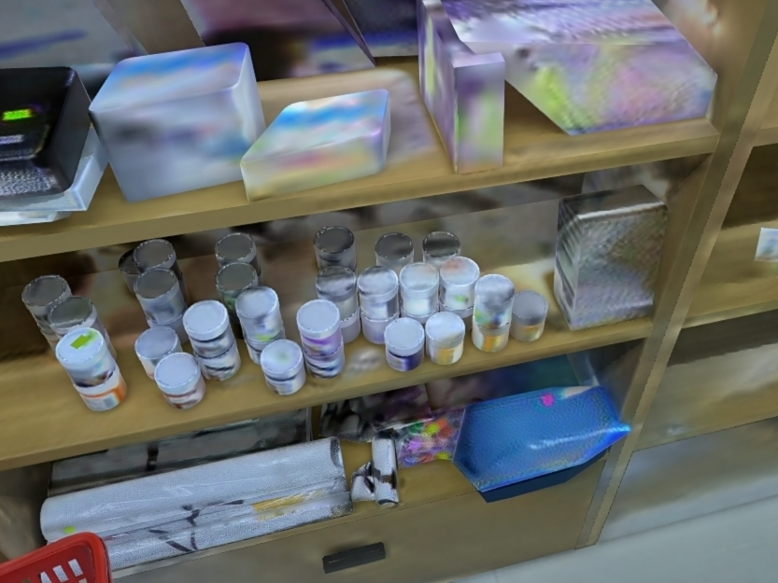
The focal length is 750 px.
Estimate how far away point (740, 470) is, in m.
1.57
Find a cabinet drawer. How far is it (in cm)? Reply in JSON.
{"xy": [686, 477], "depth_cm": 152.0}
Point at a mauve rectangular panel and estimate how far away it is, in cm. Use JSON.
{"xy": [305, 27], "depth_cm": 84.1}
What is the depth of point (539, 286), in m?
1.12
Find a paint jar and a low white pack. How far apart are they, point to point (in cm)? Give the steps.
Paint jar: pixel (406, 358), depth ~ 98.5 cm
Low white pack: pixel (302, 149), depth ~ 71.0 cm
Difference in the image plane ~ 25.9 cm
Depth difference = 98.5 - 71.0 = 27.5 cm
Total distance = sqrt(difference in the image plane**2 + depth difference**2) = sqrt(25.9**2 + 27.5**2) = 37.8 cm
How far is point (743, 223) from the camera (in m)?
1.24
